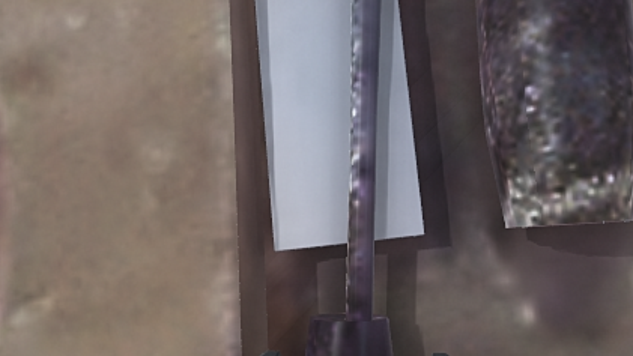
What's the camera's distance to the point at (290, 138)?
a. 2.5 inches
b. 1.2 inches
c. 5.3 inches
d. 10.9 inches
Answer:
c. 5.3 inches
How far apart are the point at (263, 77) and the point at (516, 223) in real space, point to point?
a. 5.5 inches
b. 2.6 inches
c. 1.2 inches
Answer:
b. 2.6 inches
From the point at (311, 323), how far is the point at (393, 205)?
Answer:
1.3 inches
